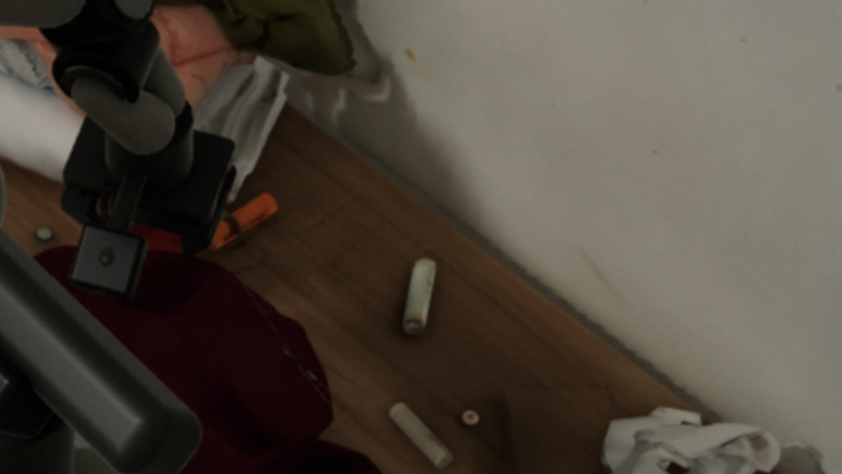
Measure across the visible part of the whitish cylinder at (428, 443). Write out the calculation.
Actual size ≈ 5.4 cm
Edge pixels: (393, 406), (448, 464)
Size in the image = √((448 - 393)² + (464 - 406)²) = 80 px
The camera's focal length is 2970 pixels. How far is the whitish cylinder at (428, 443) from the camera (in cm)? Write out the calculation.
Depth = focal length · actual size / size in the image = 2970 · 5.4 / 80 = 200.5 cm
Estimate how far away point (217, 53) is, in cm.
205.5
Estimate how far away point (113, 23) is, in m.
1.809
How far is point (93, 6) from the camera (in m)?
1.801
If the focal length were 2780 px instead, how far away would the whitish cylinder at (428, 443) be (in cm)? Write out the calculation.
Depth = focal length · actual size / size in the image = 2780 · 5.4 / 80 = 187.7 cm
